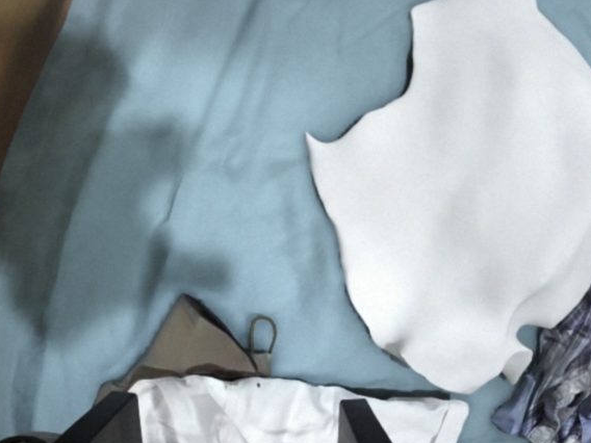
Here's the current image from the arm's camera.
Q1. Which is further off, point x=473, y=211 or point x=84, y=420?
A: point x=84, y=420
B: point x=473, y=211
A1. B

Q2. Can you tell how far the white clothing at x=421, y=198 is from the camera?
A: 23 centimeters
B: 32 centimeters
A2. B

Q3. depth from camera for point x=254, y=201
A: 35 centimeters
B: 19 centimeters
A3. A

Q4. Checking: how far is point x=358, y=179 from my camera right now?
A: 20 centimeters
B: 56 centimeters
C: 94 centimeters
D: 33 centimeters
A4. D

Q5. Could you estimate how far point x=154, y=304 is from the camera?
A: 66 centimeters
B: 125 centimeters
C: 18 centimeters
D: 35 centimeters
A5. D

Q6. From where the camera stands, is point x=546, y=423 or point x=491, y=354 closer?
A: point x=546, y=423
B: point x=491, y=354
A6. B

